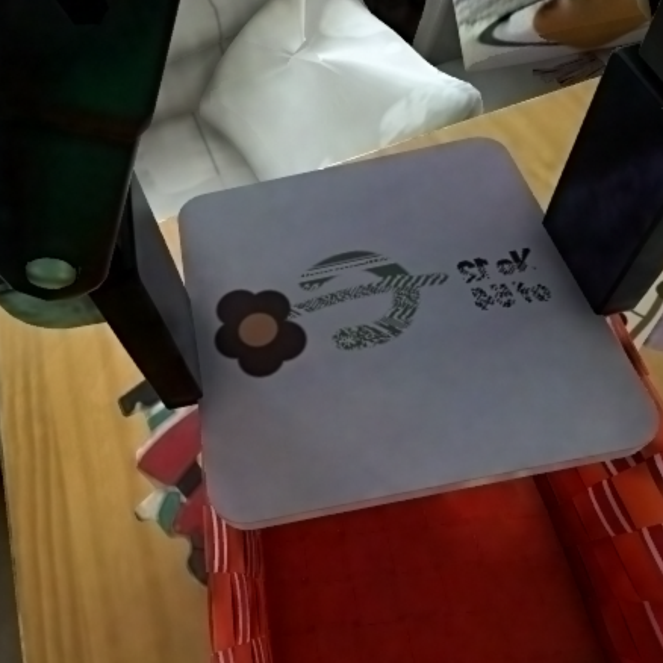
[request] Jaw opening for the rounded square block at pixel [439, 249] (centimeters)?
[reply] approximately 6.7 centimetres
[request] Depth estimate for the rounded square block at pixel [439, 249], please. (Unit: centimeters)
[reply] approximately 10.6 centimetres
